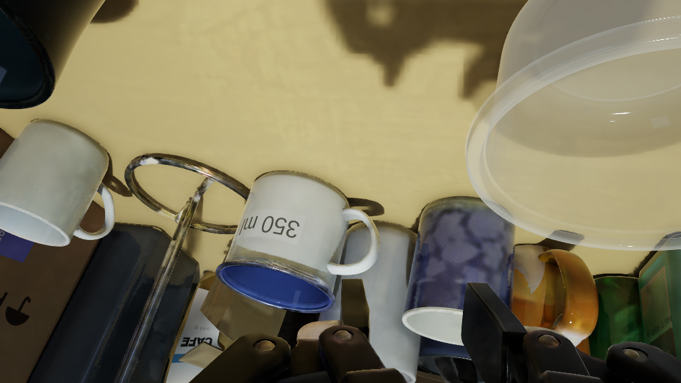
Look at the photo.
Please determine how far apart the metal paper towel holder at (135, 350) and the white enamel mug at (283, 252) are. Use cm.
My estimate is 14.6 centimetres.
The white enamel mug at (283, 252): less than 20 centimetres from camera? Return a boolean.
false
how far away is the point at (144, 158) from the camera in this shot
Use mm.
The camera is 425 millimetres from the point at (144, 158).
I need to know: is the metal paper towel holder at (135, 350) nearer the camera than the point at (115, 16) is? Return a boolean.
false
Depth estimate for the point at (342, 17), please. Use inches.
Estimated at 10.2 inches.
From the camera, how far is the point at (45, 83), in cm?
Maybe 20.5 centimetres.
